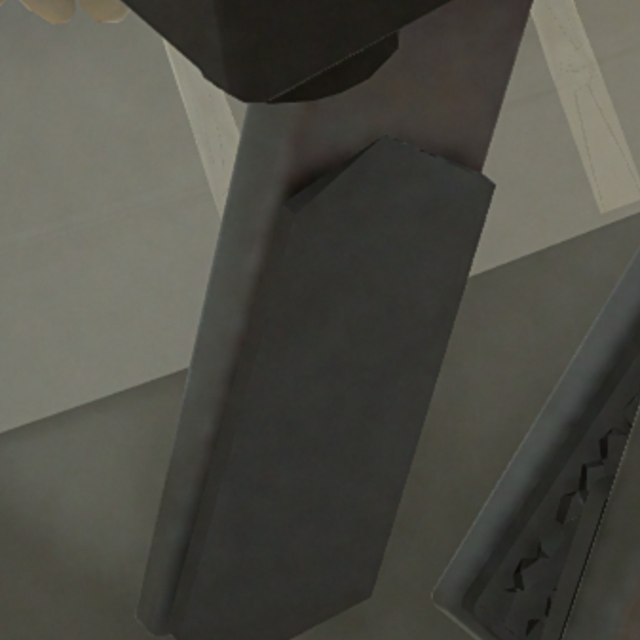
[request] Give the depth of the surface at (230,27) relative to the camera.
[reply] 29.4 centimetres
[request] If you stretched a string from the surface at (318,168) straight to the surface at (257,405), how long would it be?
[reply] 2.4 centimetres
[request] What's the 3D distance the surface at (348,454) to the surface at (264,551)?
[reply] 1.2 centimetres
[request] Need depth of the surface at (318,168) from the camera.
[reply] 36.2 centimetres
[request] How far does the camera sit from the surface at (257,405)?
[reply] 37.2 centimetres
